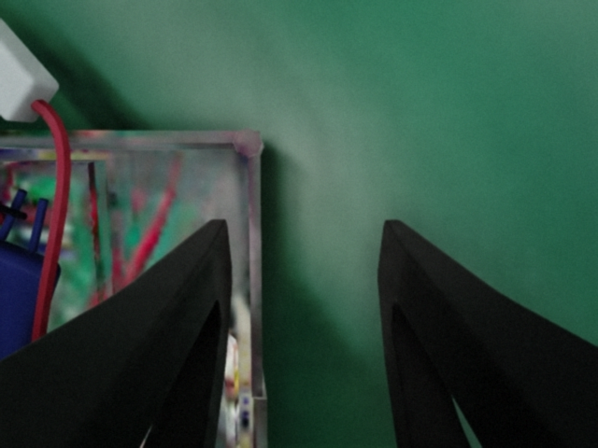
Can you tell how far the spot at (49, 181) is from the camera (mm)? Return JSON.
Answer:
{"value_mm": 94}
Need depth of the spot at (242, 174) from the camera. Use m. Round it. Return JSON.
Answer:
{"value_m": 0.10}
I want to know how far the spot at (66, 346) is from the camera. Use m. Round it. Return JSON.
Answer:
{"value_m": 0.04}
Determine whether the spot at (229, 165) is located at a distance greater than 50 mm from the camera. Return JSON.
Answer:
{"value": true}
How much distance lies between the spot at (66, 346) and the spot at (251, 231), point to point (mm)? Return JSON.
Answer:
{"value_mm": 44}
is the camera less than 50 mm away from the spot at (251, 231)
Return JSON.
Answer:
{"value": false}
